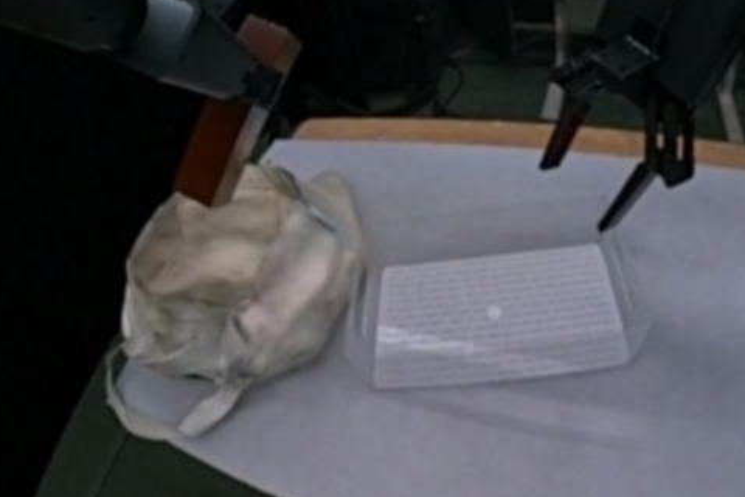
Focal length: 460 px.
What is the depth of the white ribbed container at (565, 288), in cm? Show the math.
True size: about 16.9 cm
Edge pixels: (481, 206), (502, 381)
Size in the image = sqrt((502 - 481)^2 + (381 - 206)^2) = 176 px
Depth = focal length * true size / size in the image = 460 * 16.9 / 176 = 44.2 cm
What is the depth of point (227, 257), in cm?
55.3
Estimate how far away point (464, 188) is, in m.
0.580
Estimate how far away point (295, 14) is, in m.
1.790
